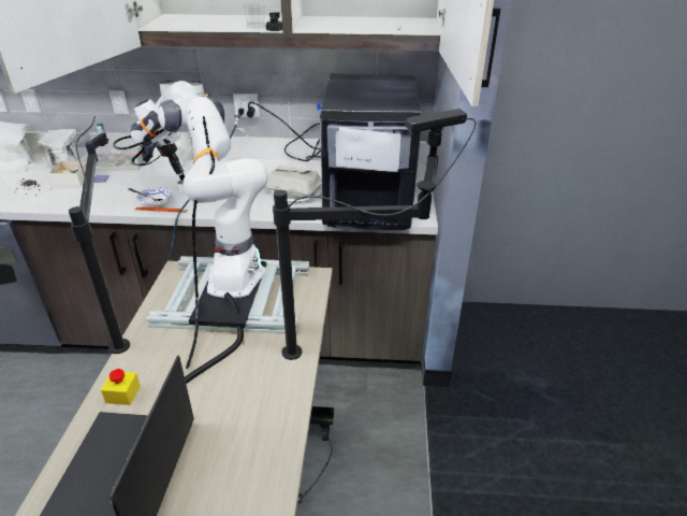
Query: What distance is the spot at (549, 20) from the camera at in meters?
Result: 2.3 meters
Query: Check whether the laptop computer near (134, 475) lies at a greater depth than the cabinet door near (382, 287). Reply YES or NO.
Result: NO
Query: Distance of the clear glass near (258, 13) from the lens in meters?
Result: 2.0 meters
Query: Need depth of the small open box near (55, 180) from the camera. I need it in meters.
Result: 2.4 meters
